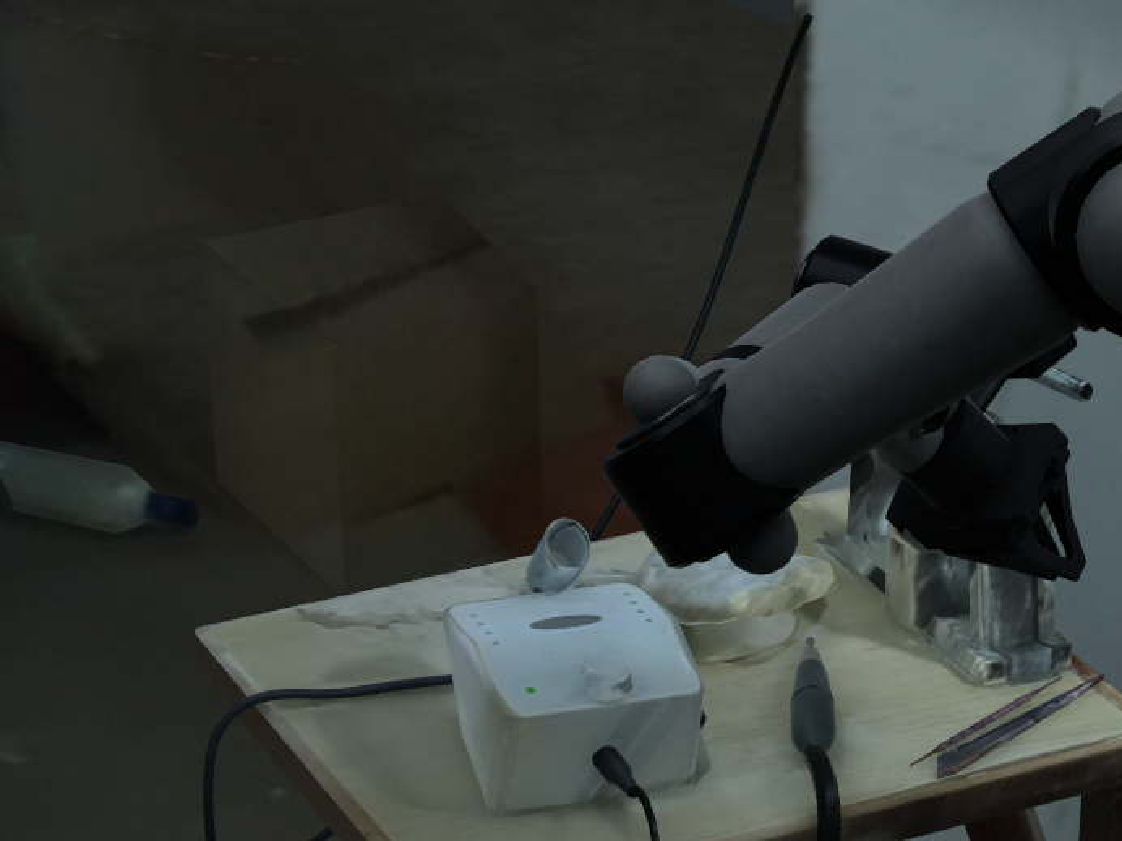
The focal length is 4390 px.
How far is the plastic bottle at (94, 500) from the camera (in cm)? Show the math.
True size ≈ 6.5 cm
Endpoints: (89, 528), (103, 462)
Size in pixels = √((103 − 89)² + (528 − 462)²) = 67 px
Depth = focal length × true size / size in pixels = 4390 × 6.5 / 67 = 425.9 cm
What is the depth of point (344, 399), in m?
4.071
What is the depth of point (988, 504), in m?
2.444
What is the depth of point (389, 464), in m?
4.131
